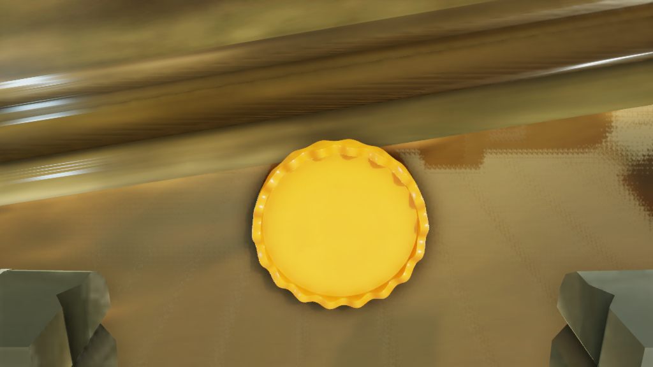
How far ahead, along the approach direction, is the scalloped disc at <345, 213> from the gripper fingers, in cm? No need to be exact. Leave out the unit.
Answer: 4
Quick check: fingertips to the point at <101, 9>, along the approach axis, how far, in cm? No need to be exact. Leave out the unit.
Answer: 5
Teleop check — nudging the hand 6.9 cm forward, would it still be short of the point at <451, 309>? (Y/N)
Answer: N
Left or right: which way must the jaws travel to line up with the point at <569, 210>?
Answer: right
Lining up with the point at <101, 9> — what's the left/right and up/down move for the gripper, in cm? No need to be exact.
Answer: left: 4 / up: 3
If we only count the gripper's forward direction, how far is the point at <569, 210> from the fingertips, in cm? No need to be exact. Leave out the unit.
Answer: 4
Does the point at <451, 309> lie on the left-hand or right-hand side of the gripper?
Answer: right
